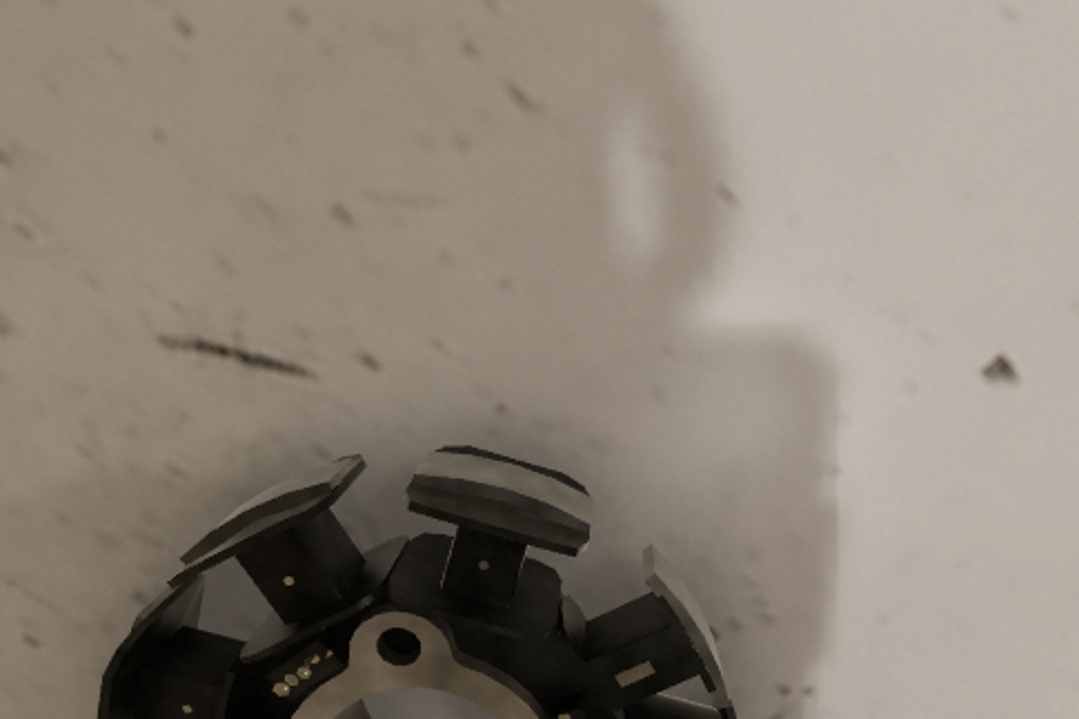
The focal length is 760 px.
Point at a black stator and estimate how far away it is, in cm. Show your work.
Location: (581, 715)
Edges: (100, 698), (731, 698)
Apparent span = 731 - 100 = 631 px
True span: about 8.8 cm
Depth = focal length * true span / apparent span = 760 * 8.8 / 631 = 10.6 cm
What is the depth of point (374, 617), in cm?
9.5
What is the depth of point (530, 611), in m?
0.098
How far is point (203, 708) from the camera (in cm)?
10.1
